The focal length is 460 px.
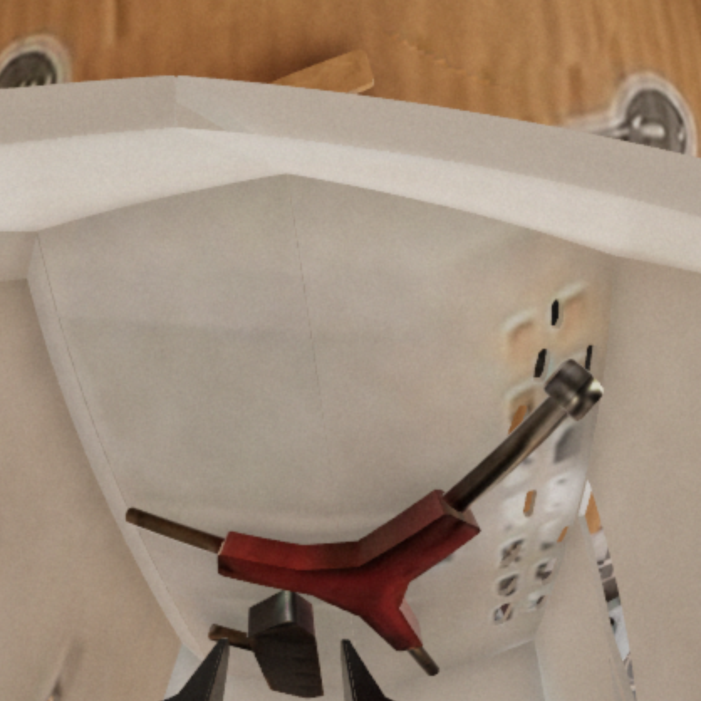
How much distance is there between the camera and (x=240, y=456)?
9.3cm

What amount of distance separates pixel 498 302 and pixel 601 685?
0.089m

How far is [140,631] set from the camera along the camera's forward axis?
0.386 ft

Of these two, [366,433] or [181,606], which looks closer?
[366,433]

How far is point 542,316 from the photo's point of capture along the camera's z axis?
0.081 metres

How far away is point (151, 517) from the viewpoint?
99 millimetres

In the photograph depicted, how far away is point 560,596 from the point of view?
0.107m

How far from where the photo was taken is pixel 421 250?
0.075 m

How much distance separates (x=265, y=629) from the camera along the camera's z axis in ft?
0.330

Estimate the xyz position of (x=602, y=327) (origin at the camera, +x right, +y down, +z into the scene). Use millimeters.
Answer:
(51, -4, 82)

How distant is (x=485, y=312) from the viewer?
80mm

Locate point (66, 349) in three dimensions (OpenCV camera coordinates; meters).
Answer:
(-0.063, 0.000, 0.088)

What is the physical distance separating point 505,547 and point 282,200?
9.6 centimetres

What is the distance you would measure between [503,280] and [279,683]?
12.9 centimetres

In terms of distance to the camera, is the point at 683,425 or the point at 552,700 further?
the point at 552,700

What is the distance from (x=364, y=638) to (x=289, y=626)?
32 millimetres

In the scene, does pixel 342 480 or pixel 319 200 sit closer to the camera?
pixel 319 200

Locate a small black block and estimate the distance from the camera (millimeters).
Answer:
(295, 641), 101 millimeters
